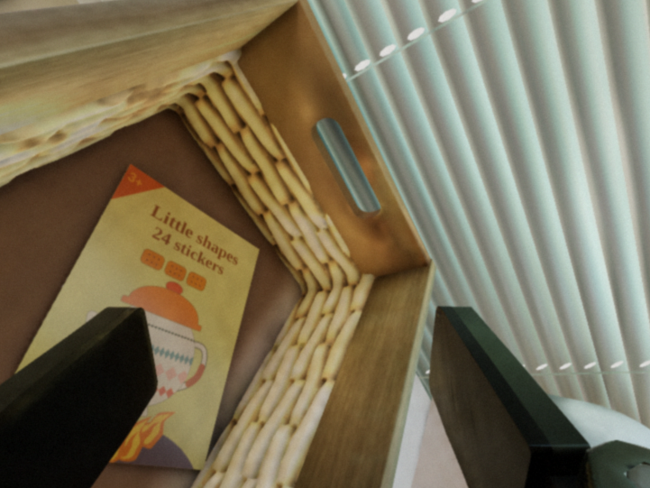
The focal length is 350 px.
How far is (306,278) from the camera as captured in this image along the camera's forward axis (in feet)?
0.971

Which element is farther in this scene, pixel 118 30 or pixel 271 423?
pixel 271 423

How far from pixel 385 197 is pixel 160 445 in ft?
0.618

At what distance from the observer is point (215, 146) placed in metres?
0.250

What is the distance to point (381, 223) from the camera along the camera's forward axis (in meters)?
0.238

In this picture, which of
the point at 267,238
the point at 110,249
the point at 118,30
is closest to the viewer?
the point at 118,30

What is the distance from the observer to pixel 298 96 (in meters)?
0.207

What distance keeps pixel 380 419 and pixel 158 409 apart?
0.384 ft

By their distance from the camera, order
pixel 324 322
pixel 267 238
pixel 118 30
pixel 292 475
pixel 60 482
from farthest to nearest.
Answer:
pixel 267 238, pixel 324 322, pixel 292 475, pixel 118 30, pixel 60 482

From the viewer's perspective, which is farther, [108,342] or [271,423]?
[271,423]

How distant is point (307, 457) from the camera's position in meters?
0.170

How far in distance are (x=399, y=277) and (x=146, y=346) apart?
200mm

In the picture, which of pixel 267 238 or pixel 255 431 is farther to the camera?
pixel 267 238

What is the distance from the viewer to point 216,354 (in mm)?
221

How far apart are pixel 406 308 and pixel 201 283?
0.131 m

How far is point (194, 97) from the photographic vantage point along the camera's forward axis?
234 millimetres

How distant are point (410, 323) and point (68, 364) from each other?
7.18 inches

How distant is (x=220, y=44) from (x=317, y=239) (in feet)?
0.463

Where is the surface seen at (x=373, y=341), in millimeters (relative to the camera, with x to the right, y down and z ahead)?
(30, 60, 213)

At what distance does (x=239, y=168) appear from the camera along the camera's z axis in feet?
0.831

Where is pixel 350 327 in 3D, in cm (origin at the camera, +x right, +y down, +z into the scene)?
(1.7, 5.6, 23.3)

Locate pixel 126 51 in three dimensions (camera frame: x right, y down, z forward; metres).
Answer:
(-0.057, -0.055, 0.104)

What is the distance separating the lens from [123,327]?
0.067 meters
